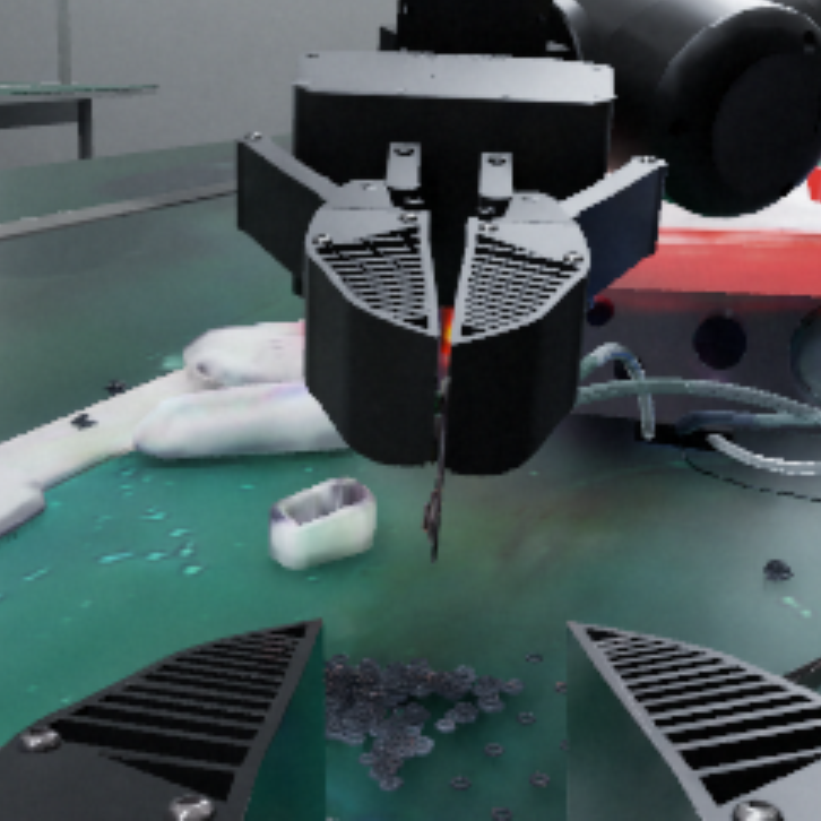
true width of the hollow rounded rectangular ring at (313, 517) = 27 millimeters
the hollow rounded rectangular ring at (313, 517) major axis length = 40 millimeters
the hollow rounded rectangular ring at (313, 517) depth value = 476 millimeters
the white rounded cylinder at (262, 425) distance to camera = 574 millimeters
